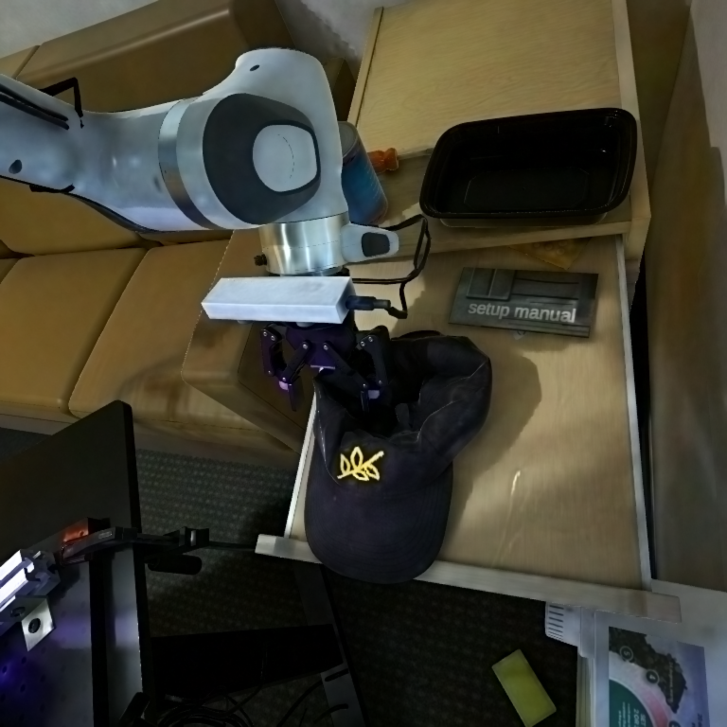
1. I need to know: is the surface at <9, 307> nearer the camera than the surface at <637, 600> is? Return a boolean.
False
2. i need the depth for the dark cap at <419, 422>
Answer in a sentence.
Its depth is about 50.7 cm.
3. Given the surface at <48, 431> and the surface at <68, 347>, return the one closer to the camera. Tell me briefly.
the surface at <68, 347>
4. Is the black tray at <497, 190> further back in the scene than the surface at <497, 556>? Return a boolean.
True
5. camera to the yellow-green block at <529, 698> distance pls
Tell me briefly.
About 91.9 cm.
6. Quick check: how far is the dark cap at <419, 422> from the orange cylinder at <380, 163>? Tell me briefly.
Looks like 36.4 cm.
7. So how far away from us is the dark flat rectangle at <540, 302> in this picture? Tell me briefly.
Roughly 52.9 cm from the viewpoint.
